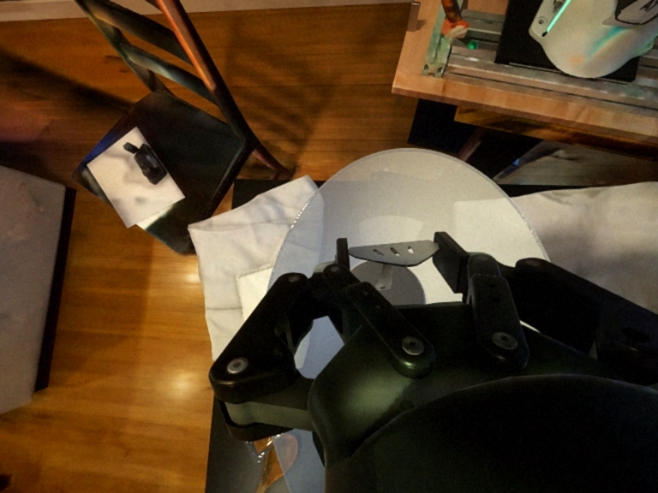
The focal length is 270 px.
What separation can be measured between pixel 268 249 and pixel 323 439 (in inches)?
17.55

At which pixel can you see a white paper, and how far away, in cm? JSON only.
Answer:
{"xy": [128, 187], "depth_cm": 91.3}

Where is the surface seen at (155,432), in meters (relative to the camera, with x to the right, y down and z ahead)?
(-0.803, 0.869, 1.288)

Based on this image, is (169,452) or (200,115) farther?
(169,452)

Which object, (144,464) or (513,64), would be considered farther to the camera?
(144,464)

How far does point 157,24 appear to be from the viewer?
619 millimetres

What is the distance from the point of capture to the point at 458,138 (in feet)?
3.687

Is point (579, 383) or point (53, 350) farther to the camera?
point (53, 350)

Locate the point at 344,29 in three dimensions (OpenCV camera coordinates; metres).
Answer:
(0.085, -1.099, 1.357)

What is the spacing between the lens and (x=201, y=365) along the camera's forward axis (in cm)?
128.9

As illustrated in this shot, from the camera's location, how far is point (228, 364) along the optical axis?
0.257 feet

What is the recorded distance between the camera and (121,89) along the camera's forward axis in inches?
59.23

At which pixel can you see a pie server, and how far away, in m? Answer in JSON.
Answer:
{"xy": [424, 255], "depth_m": 0.115}

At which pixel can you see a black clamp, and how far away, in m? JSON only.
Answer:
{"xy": [143, 155], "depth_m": 0.892}

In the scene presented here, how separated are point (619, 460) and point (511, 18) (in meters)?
0.661

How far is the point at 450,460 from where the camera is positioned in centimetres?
3.3

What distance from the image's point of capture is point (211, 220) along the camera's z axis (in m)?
0.505

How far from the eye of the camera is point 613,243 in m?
0.398

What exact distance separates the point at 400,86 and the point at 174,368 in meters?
1.474

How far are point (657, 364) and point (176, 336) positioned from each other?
154.8 centimetres

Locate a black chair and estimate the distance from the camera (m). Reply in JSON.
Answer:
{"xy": [200, 137], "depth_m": 0.897}
